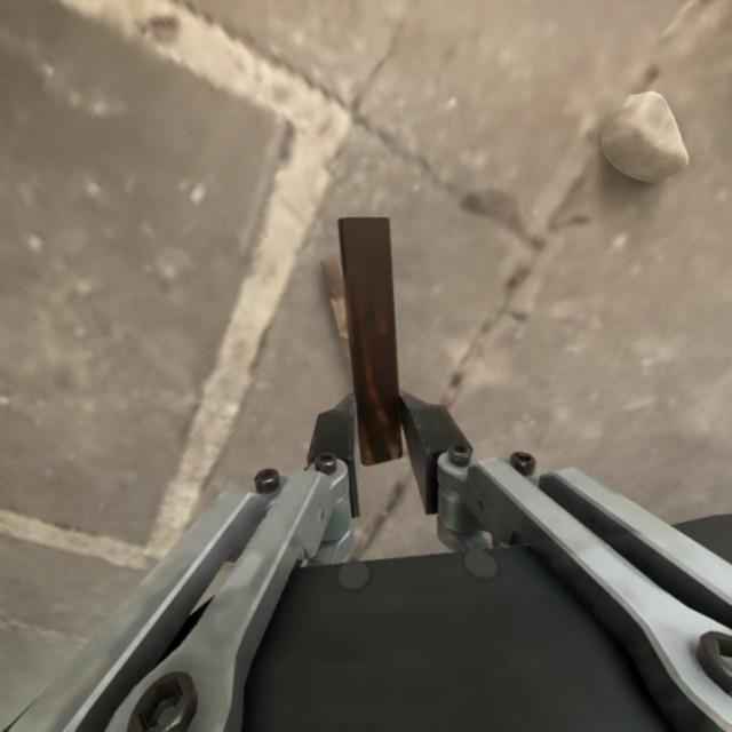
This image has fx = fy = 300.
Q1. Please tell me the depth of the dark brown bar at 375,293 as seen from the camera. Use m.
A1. approximately 0.116 m

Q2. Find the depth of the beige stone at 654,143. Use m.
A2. approximately 0.158 m

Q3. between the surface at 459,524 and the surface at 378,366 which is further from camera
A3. the surface at 378,366

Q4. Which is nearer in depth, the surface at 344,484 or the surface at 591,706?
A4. the surface at 591,706

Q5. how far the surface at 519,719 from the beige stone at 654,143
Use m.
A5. approximately 0.241 m

